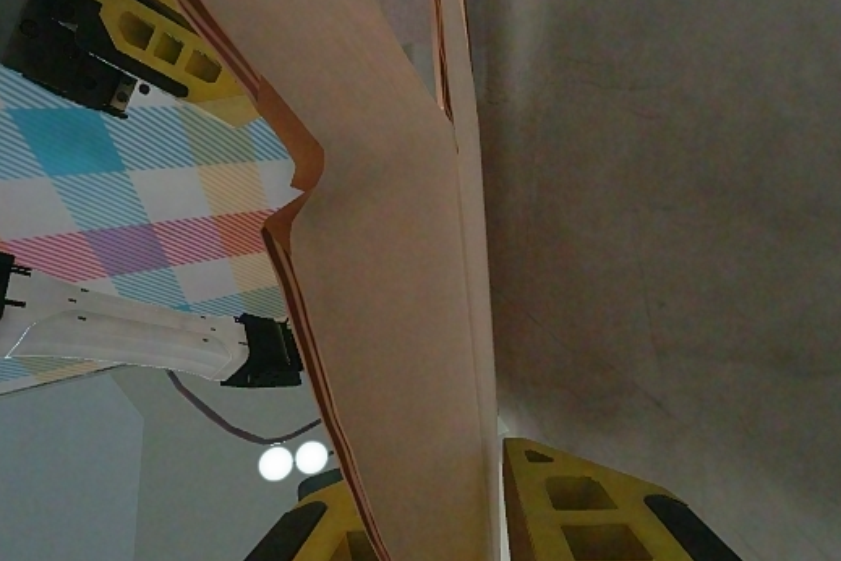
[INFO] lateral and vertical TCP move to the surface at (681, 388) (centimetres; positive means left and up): (-5.7, 0.6)
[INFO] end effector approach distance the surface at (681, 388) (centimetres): 1.9
